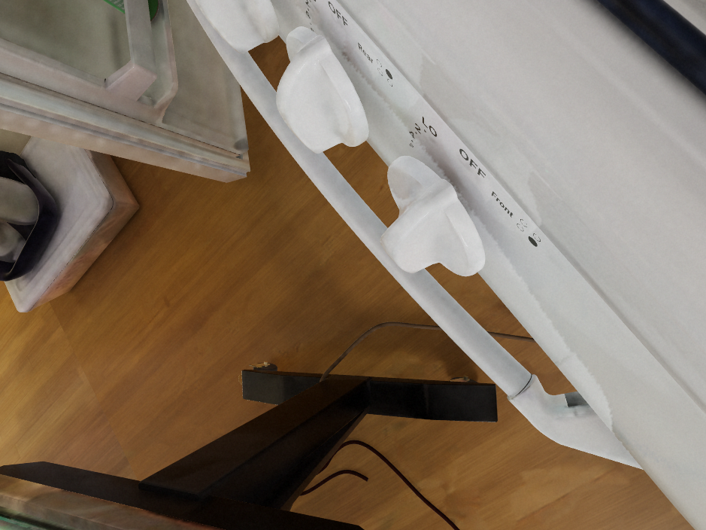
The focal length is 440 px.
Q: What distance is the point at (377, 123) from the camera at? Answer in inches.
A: Roughly 7.8 in from the viewpoint.
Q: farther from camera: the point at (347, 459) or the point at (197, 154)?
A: The point at (347, 459) is farther.
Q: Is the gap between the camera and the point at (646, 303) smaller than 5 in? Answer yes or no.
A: yes
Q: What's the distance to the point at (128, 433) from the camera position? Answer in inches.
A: Maybe 58.7 in.
